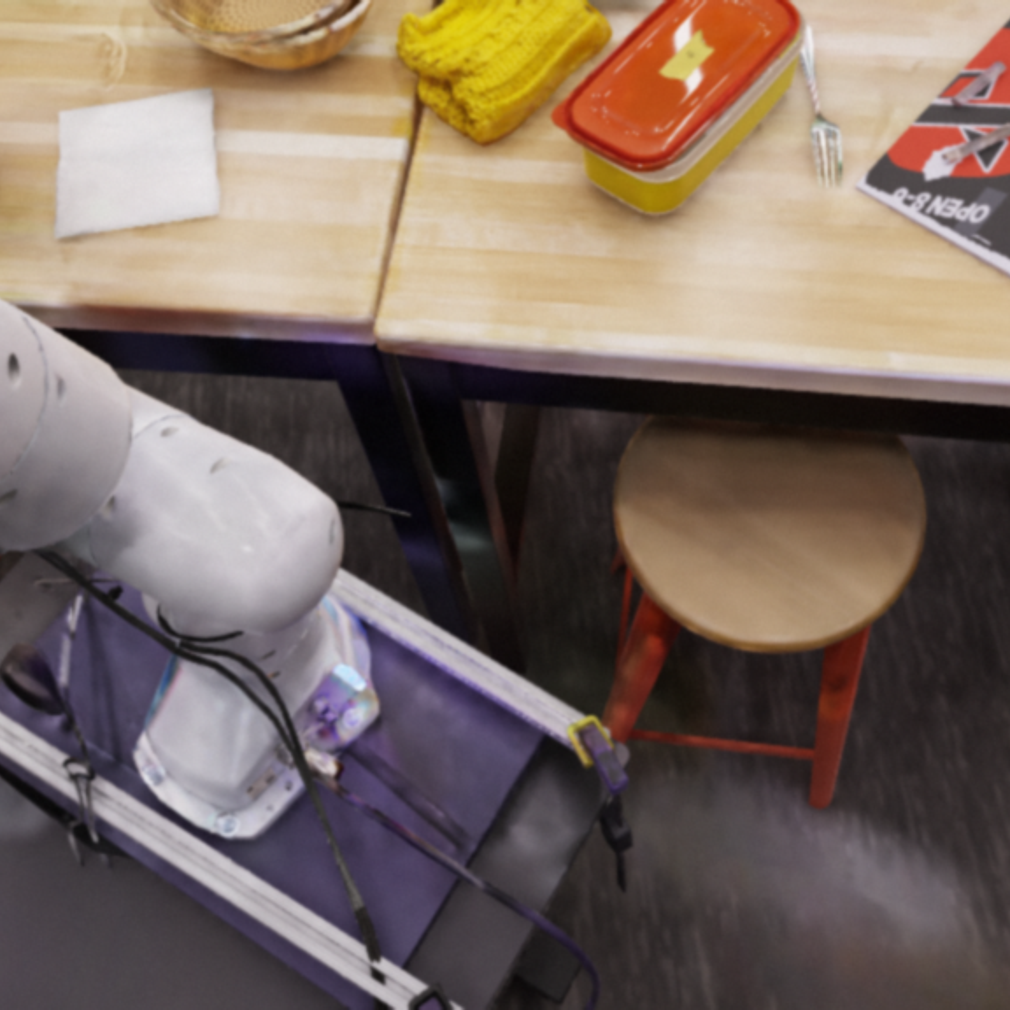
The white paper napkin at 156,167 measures 14.9 cm across.
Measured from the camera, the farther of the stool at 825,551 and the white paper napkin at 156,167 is the stool.
